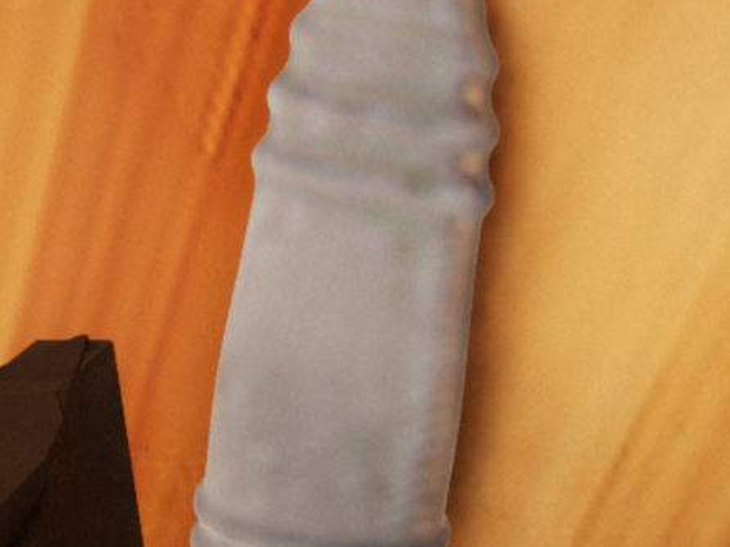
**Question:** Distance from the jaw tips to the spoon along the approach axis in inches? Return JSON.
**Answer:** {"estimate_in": 0.9}

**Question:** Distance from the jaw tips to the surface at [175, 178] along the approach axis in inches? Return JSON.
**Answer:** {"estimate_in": 1.5}

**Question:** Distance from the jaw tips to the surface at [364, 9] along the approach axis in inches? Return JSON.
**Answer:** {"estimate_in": 1.1}

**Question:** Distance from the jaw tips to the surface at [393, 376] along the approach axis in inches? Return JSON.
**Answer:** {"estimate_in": 0.8}

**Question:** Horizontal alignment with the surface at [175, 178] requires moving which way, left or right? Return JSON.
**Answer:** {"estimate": "left"}

